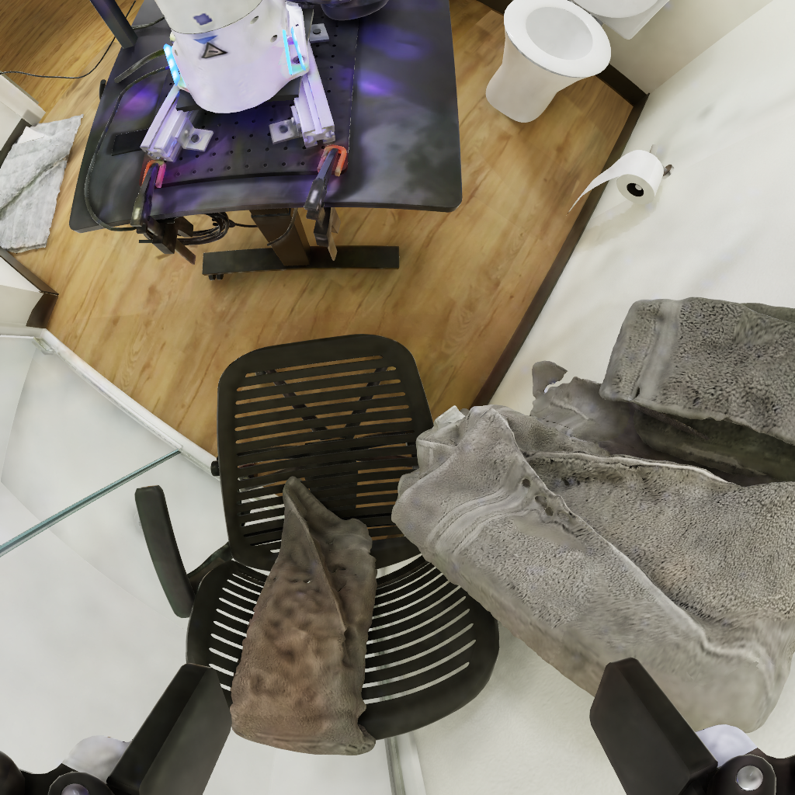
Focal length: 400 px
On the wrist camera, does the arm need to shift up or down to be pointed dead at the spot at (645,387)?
up
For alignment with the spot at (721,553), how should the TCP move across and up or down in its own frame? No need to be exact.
right by 24 cm / down by 6 cm
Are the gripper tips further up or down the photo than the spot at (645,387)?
down
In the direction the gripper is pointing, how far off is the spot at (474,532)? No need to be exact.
34 cm
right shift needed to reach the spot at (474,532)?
yes
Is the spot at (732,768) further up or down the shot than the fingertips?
down
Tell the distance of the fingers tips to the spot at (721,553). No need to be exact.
28 cm
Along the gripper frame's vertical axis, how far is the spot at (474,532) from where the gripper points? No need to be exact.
down by 11 cm
